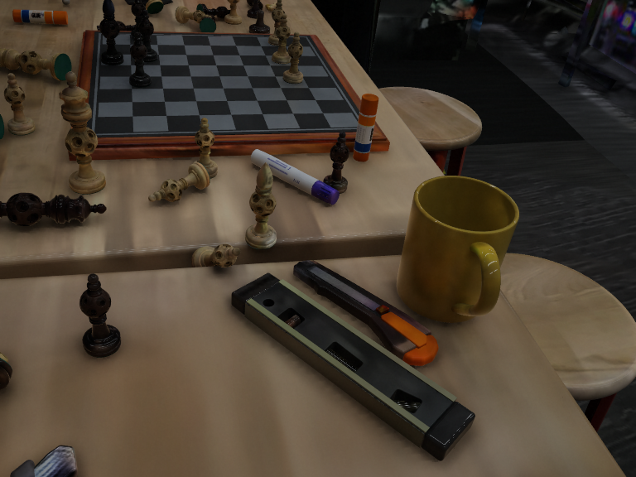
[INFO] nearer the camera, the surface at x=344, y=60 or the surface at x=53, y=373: The surface at x=53, y=373.
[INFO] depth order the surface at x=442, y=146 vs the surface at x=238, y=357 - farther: The surface at x=442, y=146.
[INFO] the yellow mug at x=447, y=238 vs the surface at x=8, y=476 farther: The yellow mug at x=447, y=238.
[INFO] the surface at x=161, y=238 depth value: 59.8 centimeters.
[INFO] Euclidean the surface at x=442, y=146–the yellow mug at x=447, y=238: 107.8 centimeters.
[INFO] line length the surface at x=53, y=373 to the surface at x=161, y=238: 17.9 centimeters.
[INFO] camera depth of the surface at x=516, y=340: 53.4 centimeters.
